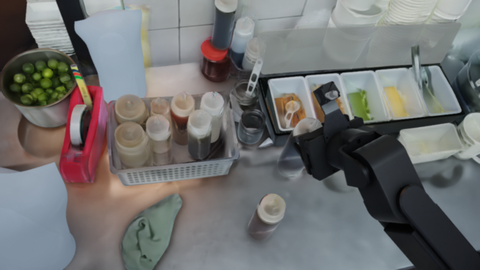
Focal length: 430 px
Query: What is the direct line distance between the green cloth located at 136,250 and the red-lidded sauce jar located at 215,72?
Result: ~0.462 meters
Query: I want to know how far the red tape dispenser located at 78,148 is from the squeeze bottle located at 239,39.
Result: ~0.432 meters
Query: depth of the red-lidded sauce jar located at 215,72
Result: ~1.077 meters
